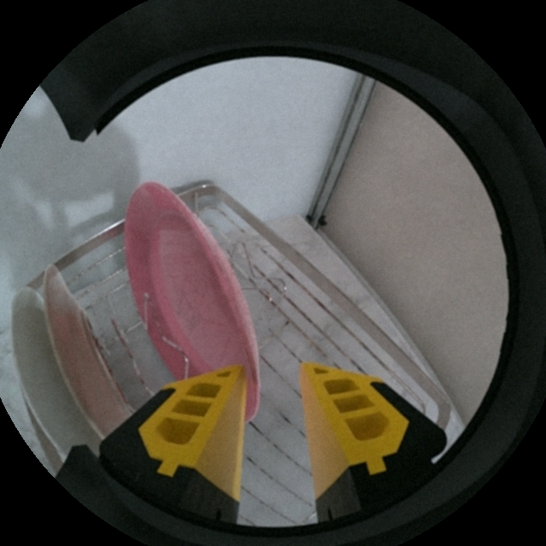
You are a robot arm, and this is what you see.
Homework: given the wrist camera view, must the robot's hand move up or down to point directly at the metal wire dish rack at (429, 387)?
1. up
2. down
2.
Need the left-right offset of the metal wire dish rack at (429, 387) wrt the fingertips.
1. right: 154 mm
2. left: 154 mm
1.
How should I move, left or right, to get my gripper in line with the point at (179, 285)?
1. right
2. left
2.
